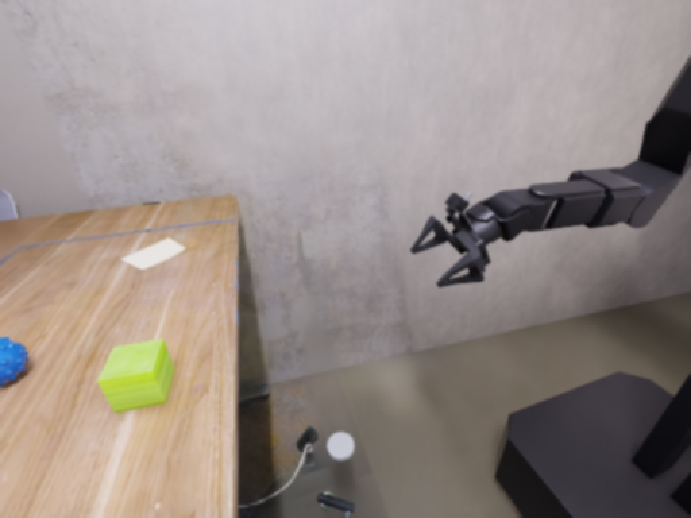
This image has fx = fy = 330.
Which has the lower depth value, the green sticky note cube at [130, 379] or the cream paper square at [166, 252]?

The green sticky note cube.

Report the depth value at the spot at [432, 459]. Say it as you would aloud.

One hundred seventeen centimetres.

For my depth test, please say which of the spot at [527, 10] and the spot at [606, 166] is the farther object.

The spot at [606, 166].

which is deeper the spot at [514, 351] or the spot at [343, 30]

The spot at [514, 351].

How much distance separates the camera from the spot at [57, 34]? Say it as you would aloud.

Eighty centimetres.

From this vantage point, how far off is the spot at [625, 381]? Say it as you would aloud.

One hundred fourteen centimetres.

